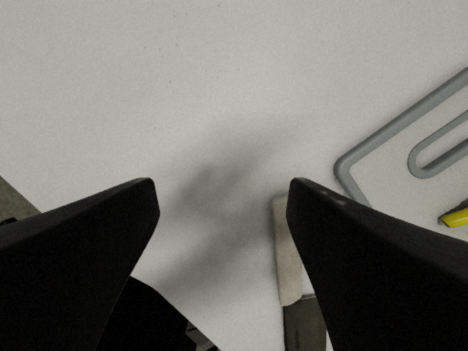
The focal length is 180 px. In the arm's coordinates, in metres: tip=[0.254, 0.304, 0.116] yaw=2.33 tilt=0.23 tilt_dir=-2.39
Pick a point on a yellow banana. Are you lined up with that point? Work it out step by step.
Yellow banana: at (456, 220)
Where the gripper would land: (228, 165)
Gap right in the picture ≈ 0.217 m
Gap up in the picture ≈ -0.050 m
Picture right, in the arm's axes = (cos(yaw), sin(yaw)) = (cos(2.33), sin(2.33)) = (-0.688, 0.725)
Picture up, in the arm's axes = (-sin(yaw), cos(yaw)) = (-0.725, -0.688)
Move = gap right · picture right + gap up · picture up = 0.217 · (-0.688, 0.725) + (-0.050) · (-0.725, -0.688) = (-0.113, 0.192) m
New position = tip + move = (0.254, 0.304) + (-0.113, 0.192) = (0.141, 0.496) m
Length of the move = √((-0.113)² + 0.192²) = 0.223 m
Lined up (within 0.02 m)? 0.223 ≥ 0.02, so no
